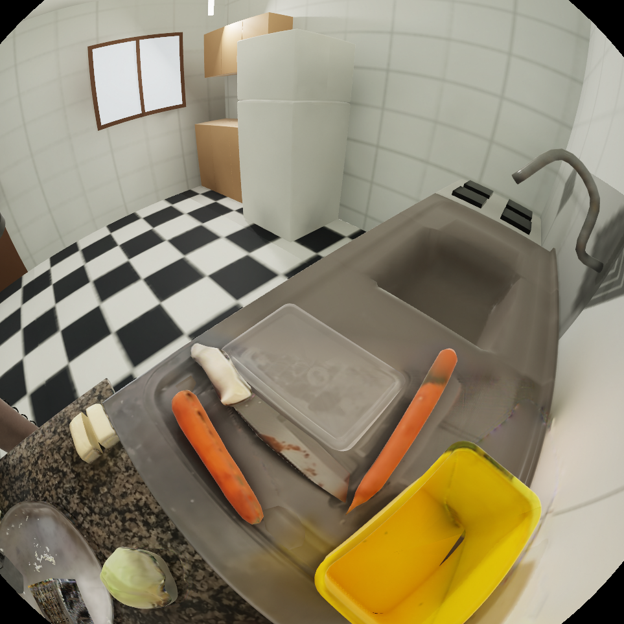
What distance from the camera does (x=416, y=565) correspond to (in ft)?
0.665

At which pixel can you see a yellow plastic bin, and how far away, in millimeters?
(381,566), 206 millimeters

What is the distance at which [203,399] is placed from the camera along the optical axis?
34.9cm

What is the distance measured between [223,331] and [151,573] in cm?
42.2

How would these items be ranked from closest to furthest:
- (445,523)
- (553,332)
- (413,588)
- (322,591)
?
(322,591) < (413,588) < (445,523) < (553,332)

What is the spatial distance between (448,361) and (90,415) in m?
0.672

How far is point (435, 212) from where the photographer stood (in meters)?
0.823

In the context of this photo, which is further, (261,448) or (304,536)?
(261,448)

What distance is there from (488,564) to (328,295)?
1.527 ft

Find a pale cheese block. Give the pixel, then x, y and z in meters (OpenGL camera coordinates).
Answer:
(90, 446), at (-0.424, -0.262, -0.373)

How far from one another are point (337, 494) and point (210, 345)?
276 millimetres

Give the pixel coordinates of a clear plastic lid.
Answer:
(347, 389)

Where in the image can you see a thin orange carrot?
[381,463]

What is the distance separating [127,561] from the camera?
227 millimetres

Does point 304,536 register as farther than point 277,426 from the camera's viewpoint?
No

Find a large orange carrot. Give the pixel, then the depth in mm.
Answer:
[232, 481], 251 mm

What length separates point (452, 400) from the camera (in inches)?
14.18

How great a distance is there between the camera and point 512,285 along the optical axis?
2.058 ft

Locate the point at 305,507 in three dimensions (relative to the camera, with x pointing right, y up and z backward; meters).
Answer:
(-0.006, -0.220, -0.261)

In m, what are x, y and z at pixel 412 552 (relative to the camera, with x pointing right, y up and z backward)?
(0.113, -0.267, -0.215)

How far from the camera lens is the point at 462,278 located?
743mm

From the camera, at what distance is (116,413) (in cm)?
30.7

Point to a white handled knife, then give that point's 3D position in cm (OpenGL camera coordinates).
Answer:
[273, 427], at (-4.7, -14.2, -32.2)
